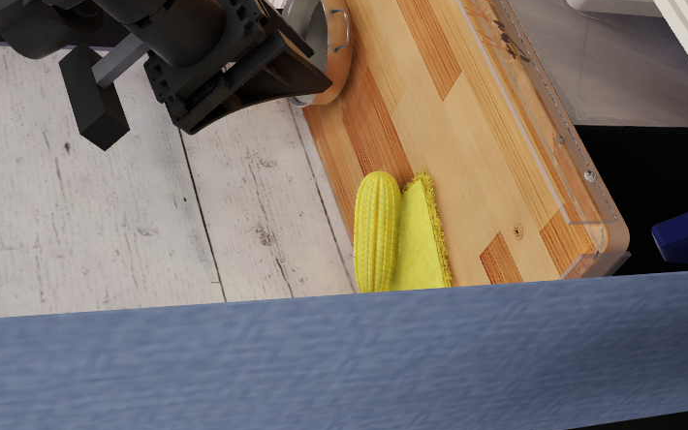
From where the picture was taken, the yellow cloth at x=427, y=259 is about 71.8 cm away.
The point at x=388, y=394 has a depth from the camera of 56.5 cm.
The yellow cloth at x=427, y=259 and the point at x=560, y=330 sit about 17.0 cm from each other.
